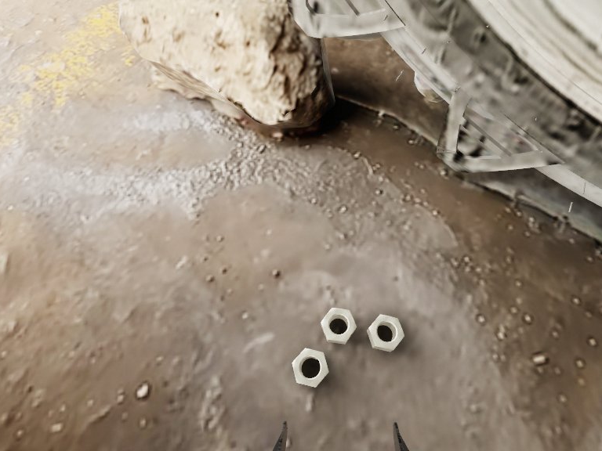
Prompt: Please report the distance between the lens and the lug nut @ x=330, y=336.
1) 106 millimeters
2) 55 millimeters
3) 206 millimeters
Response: 3

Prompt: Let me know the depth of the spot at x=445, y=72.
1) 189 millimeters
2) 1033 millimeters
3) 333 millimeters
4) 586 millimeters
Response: 1

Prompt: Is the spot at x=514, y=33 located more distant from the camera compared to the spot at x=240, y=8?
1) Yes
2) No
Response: 2

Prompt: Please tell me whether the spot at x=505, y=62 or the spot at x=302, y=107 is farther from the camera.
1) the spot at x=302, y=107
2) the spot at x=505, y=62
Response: 1

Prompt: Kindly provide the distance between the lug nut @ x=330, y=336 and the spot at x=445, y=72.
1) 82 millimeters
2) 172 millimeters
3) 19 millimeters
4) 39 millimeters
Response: 2

